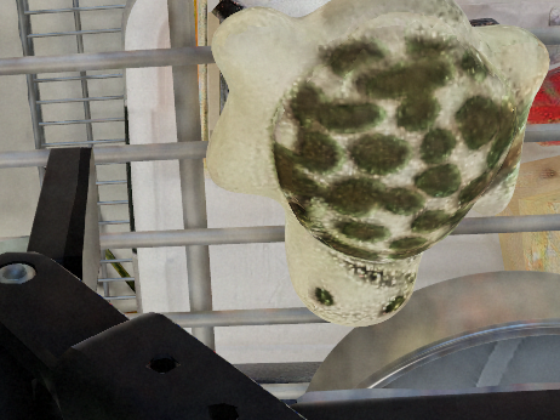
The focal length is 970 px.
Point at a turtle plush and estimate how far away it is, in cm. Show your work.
Pixel: (346, 89)
Endpoints: (262, 6), (464, 216)
Size in the image = sqrt((464 - 262)**2 + (216 - 6)**2) = 291 px
Real size ~ 5.1 cm
Depth = focal length * real size / size in the image = 970 * 5.1 / 291 = 17.0 cm
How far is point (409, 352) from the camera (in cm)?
17.7
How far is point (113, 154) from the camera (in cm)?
19.5
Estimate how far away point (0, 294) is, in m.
0.112
